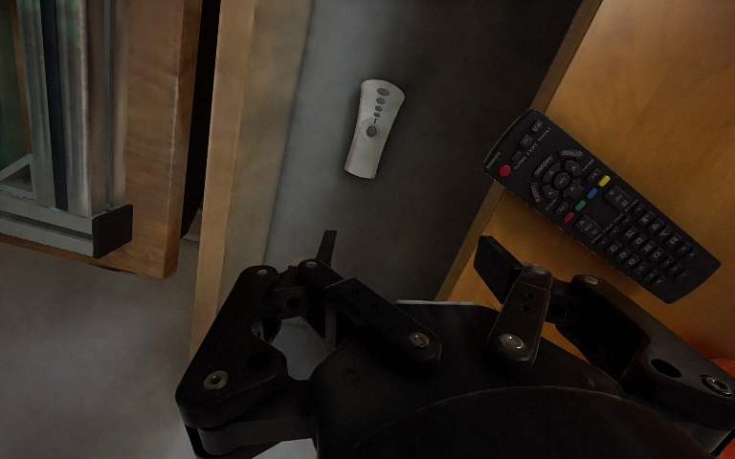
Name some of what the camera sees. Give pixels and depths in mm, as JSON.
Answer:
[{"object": "white remote control", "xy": [368, 133], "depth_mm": 380}, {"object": "black remote control", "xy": [547, 155], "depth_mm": 181}]

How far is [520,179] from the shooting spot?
18.7cm

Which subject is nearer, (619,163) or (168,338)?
(619,163)

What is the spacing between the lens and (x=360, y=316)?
82mm

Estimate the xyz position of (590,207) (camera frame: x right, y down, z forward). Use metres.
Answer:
(0.159, -0.016, 0.196)

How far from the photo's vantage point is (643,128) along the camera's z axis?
0.20 meters

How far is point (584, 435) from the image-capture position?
35 mm

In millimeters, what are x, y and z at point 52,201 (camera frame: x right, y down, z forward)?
(-241, -22, 210)

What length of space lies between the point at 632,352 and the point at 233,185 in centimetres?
29.7

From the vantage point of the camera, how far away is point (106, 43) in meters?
0.19

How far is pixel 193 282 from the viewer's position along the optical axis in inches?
28.16

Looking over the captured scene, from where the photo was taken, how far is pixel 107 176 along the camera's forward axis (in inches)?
9.06

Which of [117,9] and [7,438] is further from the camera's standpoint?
[7,438]

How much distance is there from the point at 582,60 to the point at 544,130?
0.186 feet

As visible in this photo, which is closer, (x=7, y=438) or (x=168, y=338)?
(x=7, y=438)

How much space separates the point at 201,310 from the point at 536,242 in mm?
357

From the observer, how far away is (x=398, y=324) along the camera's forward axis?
0.08 metres

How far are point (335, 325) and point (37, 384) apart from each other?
63.1cm
